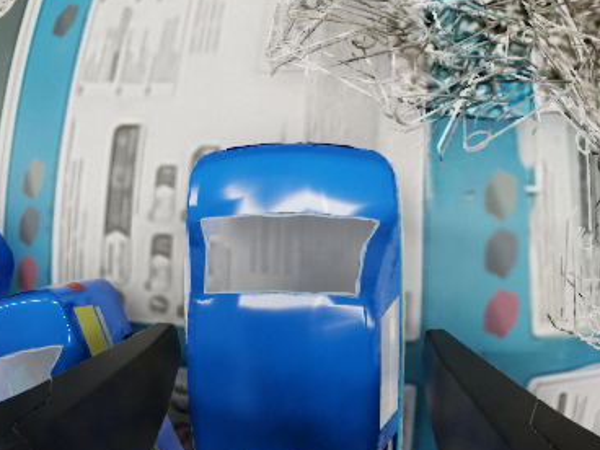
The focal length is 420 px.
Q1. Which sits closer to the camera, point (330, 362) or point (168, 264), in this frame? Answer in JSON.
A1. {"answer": "point (330, 362)"}

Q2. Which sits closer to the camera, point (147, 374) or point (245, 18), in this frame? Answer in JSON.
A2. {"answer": "point (147, 374)"}

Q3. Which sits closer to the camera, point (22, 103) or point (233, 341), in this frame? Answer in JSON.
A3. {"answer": "point (233, 341)"}

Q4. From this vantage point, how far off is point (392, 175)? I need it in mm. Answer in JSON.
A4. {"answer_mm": 81}

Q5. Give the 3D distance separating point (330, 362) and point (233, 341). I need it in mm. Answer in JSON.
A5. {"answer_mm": 17}

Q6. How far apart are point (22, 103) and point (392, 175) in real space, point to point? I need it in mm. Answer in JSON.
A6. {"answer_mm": 125}

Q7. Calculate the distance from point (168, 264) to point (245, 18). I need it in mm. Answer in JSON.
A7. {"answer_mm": 76}

